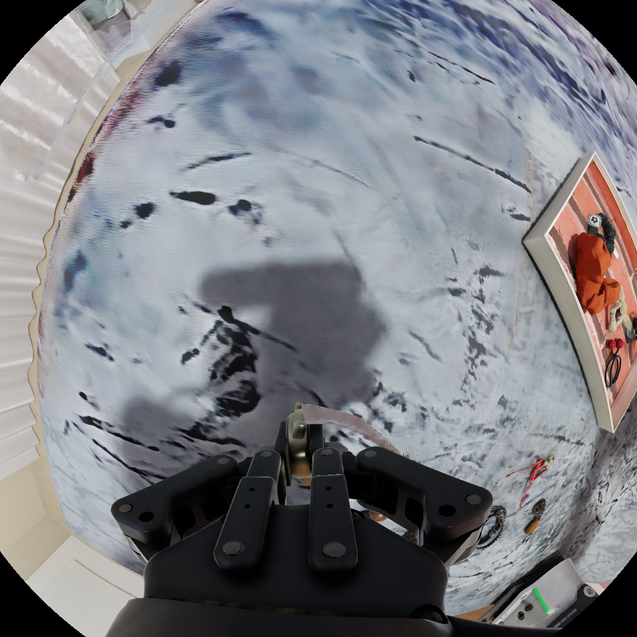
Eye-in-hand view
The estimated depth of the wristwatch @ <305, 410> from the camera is 13.8 centimetres.
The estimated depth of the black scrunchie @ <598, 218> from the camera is 20.6 centimetres.
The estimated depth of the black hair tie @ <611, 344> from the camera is 21.6 centimetres.
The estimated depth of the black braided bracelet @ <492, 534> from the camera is 22.6 centimetres.
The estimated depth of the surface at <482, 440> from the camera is 23.0 centimetres.
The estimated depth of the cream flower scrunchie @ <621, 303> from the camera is 19.7 centimetres.
